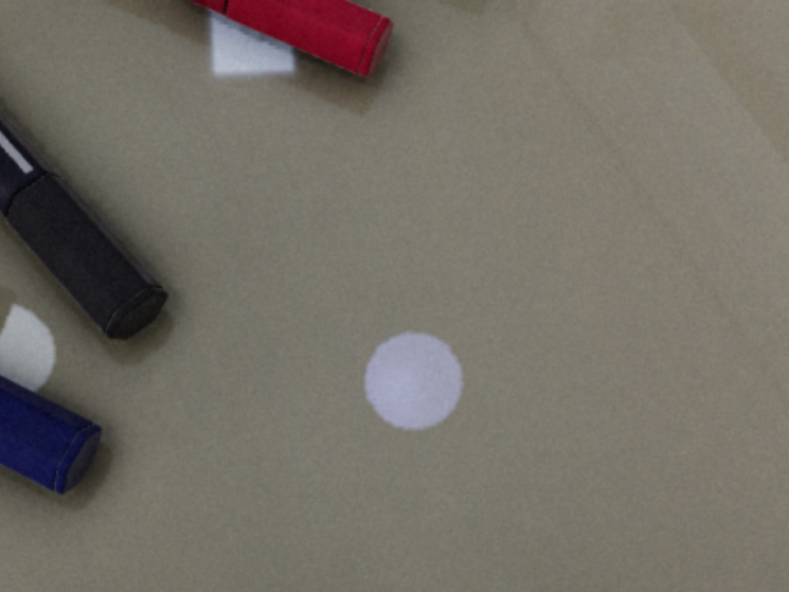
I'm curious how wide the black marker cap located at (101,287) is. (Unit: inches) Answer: Roughly 0.4 in.
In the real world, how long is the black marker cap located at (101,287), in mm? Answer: 28 mm or so.
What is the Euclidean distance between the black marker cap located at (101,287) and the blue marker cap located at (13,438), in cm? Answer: ~2.6 cm
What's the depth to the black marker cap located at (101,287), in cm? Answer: Somewhere near 17.5 cm.
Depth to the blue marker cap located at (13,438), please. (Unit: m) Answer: I'd estimate 0.167 m.
